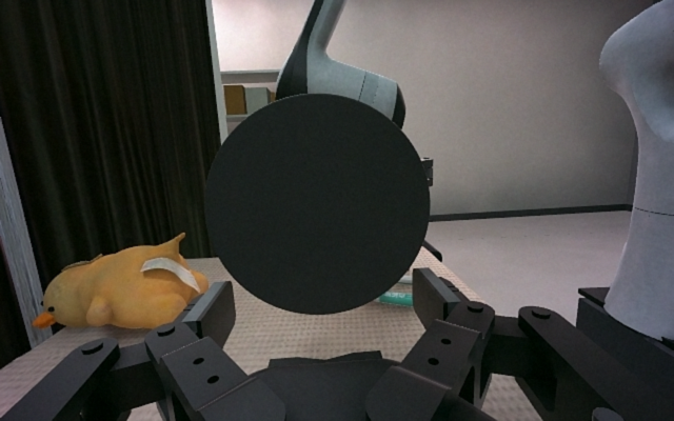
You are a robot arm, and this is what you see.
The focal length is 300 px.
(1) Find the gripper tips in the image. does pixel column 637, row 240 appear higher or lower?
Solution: Higher.
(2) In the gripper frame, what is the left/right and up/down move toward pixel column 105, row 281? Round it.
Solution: Left 26cm; down 9cm.
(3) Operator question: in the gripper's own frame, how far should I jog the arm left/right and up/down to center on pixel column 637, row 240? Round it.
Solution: Right 38cm; down 4cm.
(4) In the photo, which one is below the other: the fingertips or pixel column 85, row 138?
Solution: The fingertips.
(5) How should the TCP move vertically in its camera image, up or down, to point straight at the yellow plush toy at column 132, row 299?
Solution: Down.
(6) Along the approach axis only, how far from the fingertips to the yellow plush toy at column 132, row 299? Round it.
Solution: 22cm.
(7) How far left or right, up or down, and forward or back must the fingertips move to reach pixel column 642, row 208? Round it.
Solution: Right 38cm; up 0cm; forward 19cm.
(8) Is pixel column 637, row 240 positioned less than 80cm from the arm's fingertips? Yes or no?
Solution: Yes.
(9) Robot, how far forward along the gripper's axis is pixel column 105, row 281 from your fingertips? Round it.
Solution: 22cm.
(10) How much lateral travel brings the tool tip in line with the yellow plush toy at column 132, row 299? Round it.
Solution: Left 23cm.
